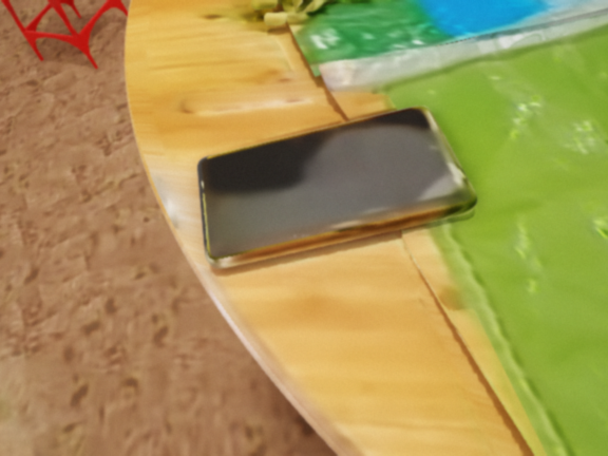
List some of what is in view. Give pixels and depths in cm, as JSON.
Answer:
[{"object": "stool", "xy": [74, 39], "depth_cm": 136.1}, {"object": "black smartphone", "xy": [373, 178], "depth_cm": 21.8}]

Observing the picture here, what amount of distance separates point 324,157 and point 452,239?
0.088 m

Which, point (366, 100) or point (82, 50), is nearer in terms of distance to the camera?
point (366, 100)

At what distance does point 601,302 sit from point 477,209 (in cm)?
7.0

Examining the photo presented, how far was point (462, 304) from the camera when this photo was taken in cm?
18.8

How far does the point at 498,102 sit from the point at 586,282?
122 mm

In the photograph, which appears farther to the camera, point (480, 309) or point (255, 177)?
point (255, 177)

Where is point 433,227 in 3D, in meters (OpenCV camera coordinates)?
(0.072, 0.000, 0.211)

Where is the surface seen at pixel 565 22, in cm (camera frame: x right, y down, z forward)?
(18.1, -14.4, 27.0)

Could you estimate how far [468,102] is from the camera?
0.818 feet

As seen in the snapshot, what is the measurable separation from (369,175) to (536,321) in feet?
0.364

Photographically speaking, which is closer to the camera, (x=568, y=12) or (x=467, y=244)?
(x=467, y=244)

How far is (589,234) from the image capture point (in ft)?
0.677

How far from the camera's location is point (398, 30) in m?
0.281

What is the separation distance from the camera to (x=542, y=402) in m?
0.164

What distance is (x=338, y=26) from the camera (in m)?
0.289

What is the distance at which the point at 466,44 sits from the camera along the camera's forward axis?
26.7 centimetres

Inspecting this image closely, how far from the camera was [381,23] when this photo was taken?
287mm
